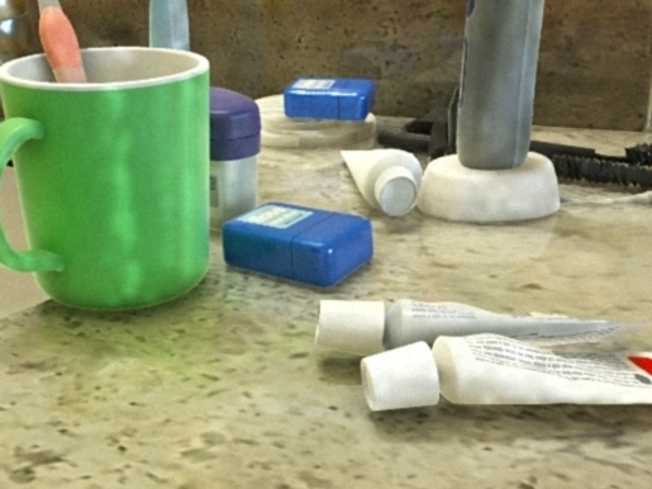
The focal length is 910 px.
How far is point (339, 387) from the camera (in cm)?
28.1
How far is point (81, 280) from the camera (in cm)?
32.7
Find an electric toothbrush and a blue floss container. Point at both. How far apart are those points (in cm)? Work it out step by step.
Electric toothbrush: at (484, 139), depth ≈ 40.7 cm
Blue floss container: at (295, 238), depth ≈ 35.1 cm
Difference in the image plane ≈ 9.9 cm
Depth difference = 40.7 - 35.1 = 5.6 cm
Straight-line distance = √(difference in the image plane² + depth difference²) = √(9.9² + 5.6²) = 11.4 cm
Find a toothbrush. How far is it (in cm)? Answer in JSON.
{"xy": [65, 60], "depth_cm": 34.9}
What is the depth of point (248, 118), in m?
0.391
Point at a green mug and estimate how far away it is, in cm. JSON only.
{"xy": [146, 229], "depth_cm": 32.1}
